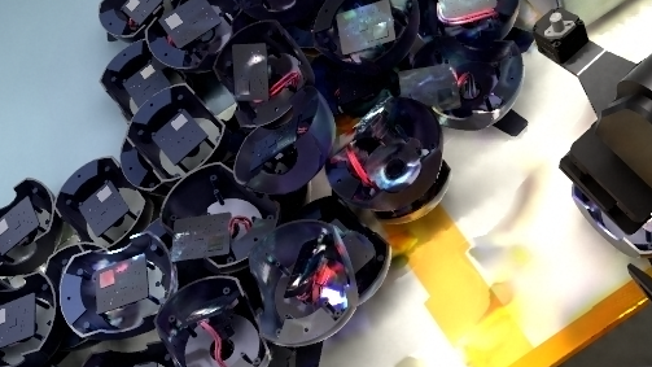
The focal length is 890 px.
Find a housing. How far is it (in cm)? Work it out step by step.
Location: (266, 60)
Edge pixels: (229, 93), (304, 55)
Span in the image = √((304 − 229)² + (93 − 55)²) = 84 px
True span ≈ 7.9 cm
Depth = focal length × true span ÷ span in the image = 890 × 7.9 ÷ 84 = 83.7 cm
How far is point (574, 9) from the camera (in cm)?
77.5
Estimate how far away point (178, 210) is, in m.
0.784
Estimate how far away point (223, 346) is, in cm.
75.4
